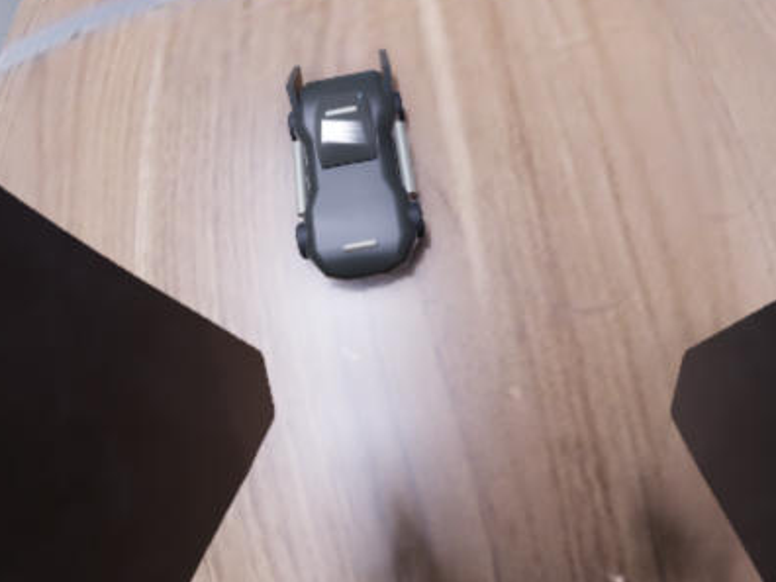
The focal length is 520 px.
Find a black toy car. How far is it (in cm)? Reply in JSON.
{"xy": [357, 108], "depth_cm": 13.8}
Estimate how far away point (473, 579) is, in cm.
12.7
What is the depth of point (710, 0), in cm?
18.1
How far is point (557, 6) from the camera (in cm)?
17.4
